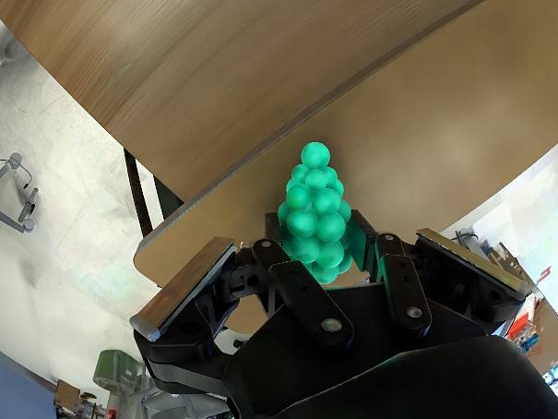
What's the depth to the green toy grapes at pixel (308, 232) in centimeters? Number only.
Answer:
14.1
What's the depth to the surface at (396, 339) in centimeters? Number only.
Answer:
7.3
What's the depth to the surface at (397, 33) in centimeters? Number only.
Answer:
23.9
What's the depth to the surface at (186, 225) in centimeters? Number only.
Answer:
19.4
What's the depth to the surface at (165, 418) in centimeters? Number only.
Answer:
113.4
